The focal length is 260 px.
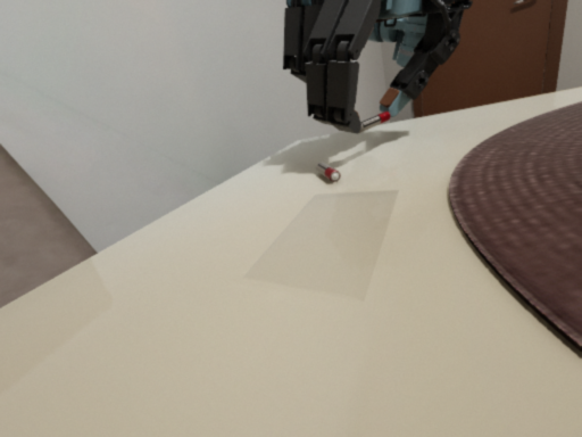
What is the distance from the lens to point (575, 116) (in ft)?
0.66

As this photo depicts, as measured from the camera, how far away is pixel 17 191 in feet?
1.22

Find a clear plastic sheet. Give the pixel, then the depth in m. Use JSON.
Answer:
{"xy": [341, 250], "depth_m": 0.131}

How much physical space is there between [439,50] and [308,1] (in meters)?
0.13

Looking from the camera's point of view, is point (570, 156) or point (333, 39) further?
point (333, 39)

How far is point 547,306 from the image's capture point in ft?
0.25

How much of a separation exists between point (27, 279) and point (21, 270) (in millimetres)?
15

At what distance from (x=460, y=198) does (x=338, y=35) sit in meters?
0.15

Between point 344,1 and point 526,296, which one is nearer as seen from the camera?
point 526,296

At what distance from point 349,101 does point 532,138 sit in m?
0.13

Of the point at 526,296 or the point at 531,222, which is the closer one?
the point at 526,296

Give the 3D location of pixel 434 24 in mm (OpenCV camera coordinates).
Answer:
(133, -180, 241)

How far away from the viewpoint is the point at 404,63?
1.385 feet

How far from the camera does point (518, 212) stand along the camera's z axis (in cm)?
11.8

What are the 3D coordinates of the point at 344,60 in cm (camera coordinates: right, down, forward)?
(4.2, -12.3, 20.3)

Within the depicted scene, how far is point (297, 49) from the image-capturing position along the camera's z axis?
25.6cm

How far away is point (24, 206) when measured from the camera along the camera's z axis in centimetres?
37.2

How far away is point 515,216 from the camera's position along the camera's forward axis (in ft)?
0.38
